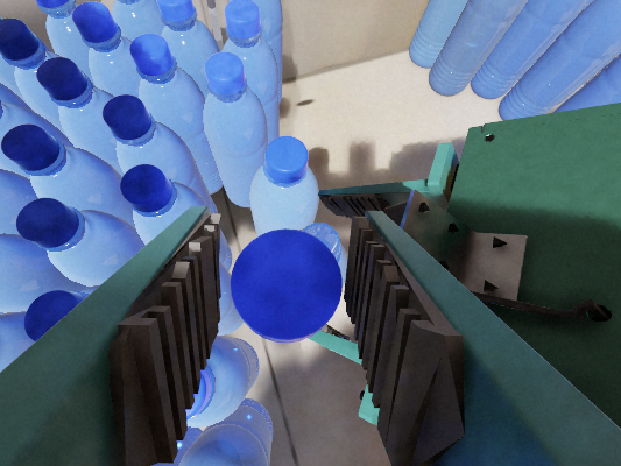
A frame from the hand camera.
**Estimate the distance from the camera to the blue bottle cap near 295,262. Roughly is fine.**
3 inches.

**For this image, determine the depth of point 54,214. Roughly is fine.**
7 inches.

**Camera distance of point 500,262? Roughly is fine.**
5 inches.

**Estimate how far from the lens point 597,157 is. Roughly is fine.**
5 inches.

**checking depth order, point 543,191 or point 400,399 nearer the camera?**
Point 400,399.

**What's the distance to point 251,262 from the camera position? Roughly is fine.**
3 inches.

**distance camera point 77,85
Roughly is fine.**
9 inches.

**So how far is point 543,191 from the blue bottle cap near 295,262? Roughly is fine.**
4 inches.

